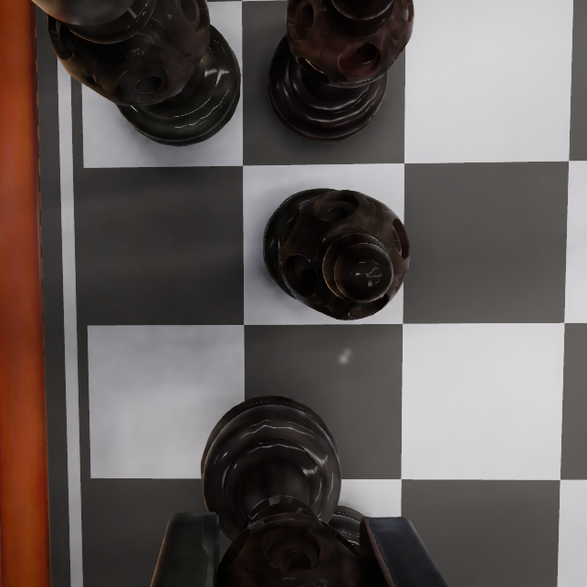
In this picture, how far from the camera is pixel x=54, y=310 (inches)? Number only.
5.7
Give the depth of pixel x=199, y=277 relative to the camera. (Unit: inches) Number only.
5.7
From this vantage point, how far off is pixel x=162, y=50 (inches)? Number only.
3.3
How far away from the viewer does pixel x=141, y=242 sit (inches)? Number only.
5.6
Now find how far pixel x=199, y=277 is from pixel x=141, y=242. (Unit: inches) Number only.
0.7
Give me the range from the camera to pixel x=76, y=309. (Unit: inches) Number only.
5.7
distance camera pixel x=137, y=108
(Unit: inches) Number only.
5.0
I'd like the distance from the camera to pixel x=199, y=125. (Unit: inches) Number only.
5.1
